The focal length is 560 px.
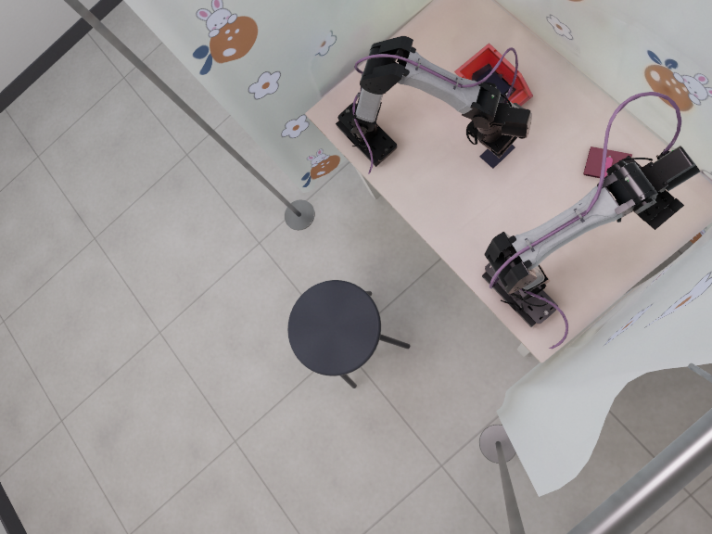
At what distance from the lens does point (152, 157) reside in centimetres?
270.7

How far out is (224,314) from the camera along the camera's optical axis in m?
2.45

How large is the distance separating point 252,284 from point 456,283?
0.88m

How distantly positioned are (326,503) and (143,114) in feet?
6.62

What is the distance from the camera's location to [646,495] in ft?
1.01

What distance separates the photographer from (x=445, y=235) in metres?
1.54

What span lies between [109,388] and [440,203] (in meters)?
1.78

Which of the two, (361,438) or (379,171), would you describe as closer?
(379,171)

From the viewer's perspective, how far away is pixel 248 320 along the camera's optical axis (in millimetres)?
2416

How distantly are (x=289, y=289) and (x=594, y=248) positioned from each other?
4.343 ft

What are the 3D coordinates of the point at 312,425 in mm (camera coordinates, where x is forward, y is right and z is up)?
(2258, -174, -639)

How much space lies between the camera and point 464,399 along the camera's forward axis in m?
2.15

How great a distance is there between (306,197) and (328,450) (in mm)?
1071

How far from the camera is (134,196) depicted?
2683mm

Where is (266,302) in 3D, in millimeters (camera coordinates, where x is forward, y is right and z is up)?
(2415, -387, -154)

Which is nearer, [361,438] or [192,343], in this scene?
[361,438]

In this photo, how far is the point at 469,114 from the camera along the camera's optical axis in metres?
1.26

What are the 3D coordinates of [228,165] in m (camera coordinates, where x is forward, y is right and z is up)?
(2.602, -0.594, 0.473)

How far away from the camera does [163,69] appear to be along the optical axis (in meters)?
2.80

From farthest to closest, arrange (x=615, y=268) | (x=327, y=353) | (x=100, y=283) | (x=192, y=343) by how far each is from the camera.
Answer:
(x=100, y=283)
(x=192, y=343)
(x=327, y=353)
(x=615, y=268)

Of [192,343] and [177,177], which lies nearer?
[192,343]

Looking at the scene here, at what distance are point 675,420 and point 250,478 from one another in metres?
1.61

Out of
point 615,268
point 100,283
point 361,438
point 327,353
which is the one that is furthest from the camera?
point 100,283
